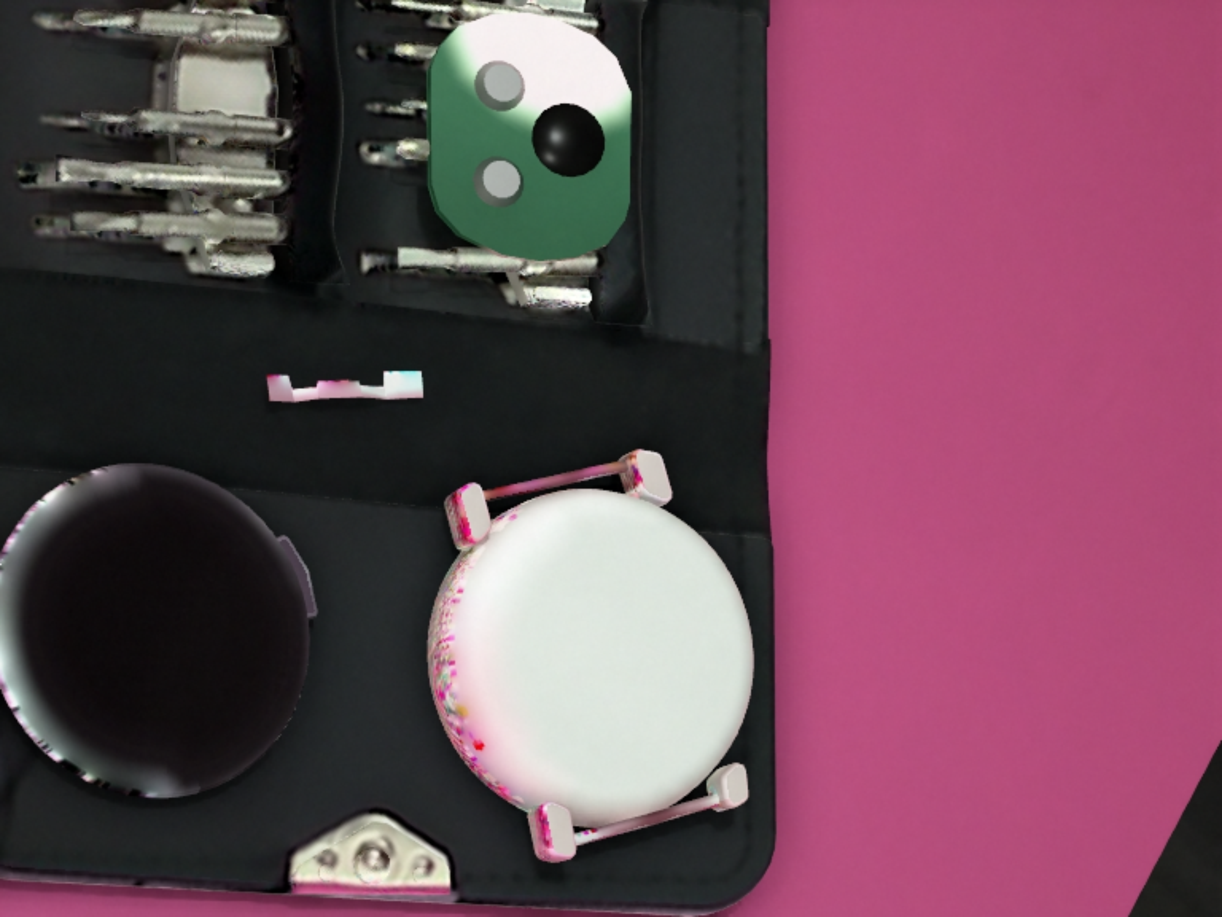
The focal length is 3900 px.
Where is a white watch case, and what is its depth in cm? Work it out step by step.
Pixel: (541, 686)
Opposite edges: (534, 479), (643, 827)
Span in the image = sqrt((643 - 534)^2 + (827 - 479)^2) = 365 px
Actual span: about 4.5 cm
Distance from the camera = focal length * actual span / span in the image = 3900 * 4.5 / 365 = 48.1 cm
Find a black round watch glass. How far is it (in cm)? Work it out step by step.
Pixel: (150, 594)
Opposite edges: (158, 464), (158, 797)
Span in the image = 797 - 464 = 333 px
Actual span: about 4.0 cm
Distance from the camera = focal length * actual span / span in the image = 3900 * 4.0 / 333 = 46.8 cm
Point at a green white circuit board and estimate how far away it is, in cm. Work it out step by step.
Pixel: (548, 164)
Opposite edges: (529, 12), (529, 260)
Span in the image = 260 - 12 = 248 px
Actual span: about 3.2 cm
Distance from the camera = focal length * actual span / span in the image = 3900 * 3.2 / 248 = 50.3 cm
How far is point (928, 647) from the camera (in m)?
0.509
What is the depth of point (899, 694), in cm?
50.6
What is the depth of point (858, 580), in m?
0.507
